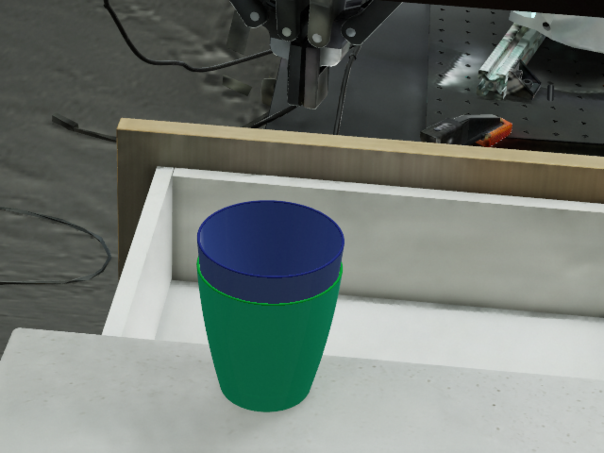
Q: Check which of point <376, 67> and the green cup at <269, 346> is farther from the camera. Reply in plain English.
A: Between point <376, 67> and the green cup at <269, 346>, the greater distance from the camera belongs to point <376, 67>.
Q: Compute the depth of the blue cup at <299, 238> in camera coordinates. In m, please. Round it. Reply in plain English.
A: Looking through the camera, the blue cup at <299, 238> is about 0.9 m away.
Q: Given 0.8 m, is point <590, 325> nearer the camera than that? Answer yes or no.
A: no
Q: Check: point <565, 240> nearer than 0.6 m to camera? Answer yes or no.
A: no
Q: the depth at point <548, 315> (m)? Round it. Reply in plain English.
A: The picture puts point <548, 315> at a depth of 1.3 m.
